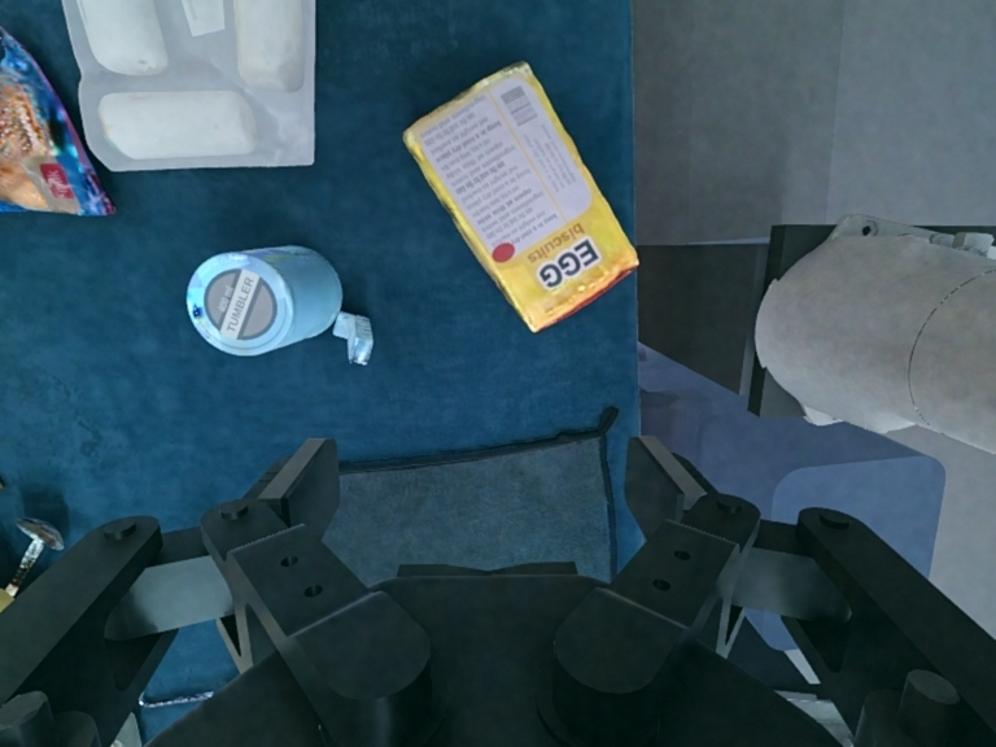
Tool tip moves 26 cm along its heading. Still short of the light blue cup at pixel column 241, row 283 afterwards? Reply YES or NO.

NO.

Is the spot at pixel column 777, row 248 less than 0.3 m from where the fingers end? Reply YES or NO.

NO.

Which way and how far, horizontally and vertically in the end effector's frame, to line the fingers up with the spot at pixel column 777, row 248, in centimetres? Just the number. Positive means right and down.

25.6, -5.8

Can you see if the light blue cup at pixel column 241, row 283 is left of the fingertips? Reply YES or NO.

YES.

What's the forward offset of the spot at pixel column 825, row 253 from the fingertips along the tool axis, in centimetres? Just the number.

26.9

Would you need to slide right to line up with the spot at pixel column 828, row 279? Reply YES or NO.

YES.

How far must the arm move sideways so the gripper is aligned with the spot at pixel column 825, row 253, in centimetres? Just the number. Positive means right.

28.5

